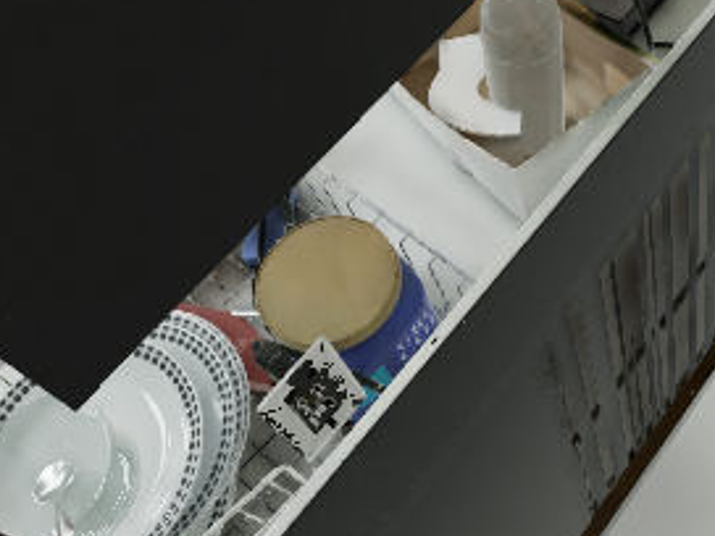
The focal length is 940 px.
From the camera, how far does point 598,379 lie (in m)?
1.32

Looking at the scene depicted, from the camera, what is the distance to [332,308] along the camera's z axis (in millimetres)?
947

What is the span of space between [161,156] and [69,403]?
0.515ft

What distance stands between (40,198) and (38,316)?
72mm

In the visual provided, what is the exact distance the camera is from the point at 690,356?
1.66 m

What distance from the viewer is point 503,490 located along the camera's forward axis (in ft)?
4.03

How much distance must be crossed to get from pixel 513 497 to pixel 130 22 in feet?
3.17

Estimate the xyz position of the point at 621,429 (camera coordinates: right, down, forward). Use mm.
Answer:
(441, 270, 1544)

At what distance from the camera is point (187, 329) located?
3.515 feet

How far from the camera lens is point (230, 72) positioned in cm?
53.8

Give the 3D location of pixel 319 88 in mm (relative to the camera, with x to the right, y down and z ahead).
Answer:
(-22, -113, 596)

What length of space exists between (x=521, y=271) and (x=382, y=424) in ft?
0.69

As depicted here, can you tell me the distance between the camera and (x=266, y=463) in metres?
1.06

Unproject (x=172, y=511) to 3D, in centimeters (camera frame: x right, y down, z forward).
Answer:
(-17.3, 23.2, 95.7)

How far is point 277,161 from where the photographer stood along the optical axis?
0.60 meters

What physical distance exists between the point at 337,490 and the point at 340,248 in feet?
0.79

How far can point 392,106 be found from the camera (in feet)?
4.19
